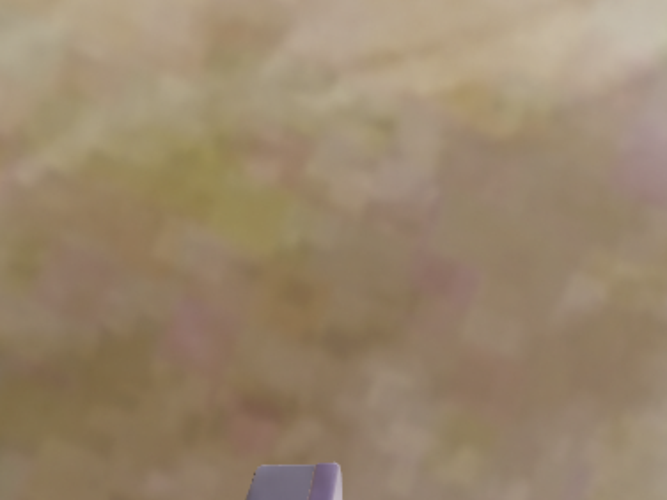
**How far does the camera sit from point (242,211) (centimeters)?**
Point (242,211) sits about 95.3 cm away.

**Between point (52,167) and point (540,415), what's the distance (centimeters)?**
About 26.6 cm.

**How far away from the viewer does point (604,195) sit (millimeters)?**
I'd estimate 938 mm.

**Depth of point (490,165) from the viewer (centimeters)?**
I'd estimate 94.0 cm.

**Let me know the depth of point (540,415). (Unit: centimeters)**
95.8 cm.

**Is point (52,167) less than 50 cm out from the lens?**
No

